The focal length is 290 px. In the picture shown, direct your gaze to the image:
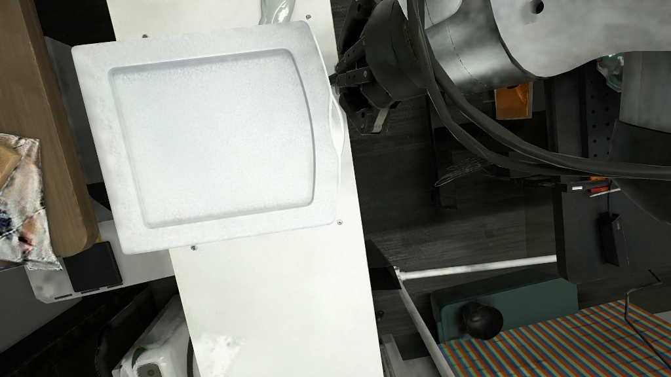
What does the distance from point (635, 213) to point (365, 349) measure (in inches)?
22.16

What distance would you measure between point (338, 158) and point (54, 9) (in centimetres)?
153.5

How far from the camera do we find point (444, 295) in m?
1.316

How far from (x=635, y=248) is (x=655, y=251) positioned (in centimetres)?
4.3

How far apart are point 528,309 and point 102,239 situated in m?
1.594

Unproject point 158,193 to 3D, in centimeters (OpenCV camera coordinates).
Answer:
(-15.6, 0.4, 25.6)

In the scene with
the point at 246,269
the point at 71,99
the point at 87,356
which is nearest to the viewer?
the point at 246,269

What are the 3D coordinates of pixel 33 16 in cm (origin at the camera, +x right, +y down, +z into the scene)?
(-48.1, -27.5, 46.2)

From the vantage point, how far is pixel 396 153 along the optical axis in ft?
4.241

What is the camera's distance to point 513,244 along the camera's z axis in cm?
139.5

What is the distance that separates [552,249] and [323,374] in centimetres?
142.3

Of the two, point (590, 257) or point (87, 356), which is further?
point (87, 356)

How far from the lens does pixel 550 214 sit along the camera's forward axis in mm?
1387

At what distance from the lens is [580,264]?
0.549 meters

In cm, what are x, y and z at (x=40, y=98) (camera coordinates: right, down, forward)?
(-46.9, -14.3, 46.1)

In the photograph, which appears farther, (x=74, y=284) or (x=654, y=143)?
(x=74, y=284)

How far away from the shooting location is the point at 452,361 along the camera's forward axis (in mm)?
1139

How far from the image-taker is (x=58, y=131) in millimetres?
473

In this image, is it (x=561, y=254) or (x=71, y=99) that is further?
(x=71, y=99)

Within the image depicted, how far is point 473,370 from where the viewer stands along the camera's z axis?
1.085 metres

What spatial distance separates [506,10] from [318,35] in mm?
336

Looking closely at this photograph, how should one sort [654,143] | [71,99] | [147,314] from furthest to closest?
1. [147,314]
2. [71,99]
3. [654,143]

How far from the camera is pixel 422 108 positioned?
4.177 ft
